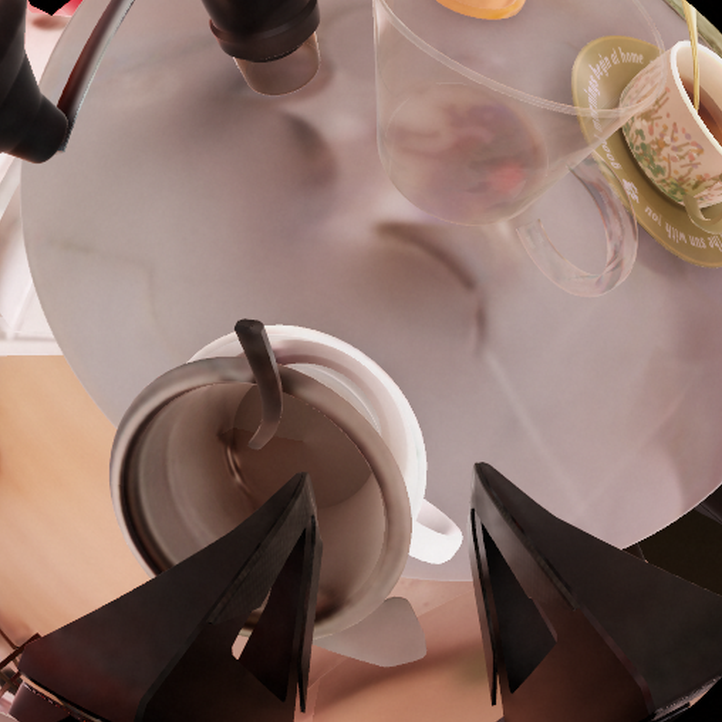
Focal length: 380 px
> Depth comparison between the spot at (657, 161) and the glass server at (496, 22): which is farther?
The spot at (657, 161) is deeper.
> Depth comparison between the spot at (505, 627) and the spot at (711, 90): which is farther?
The spot at (711, 90) is deeper.
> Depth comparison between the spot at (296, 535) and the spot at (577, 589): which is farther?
The spot at (296, 535) is deeper.
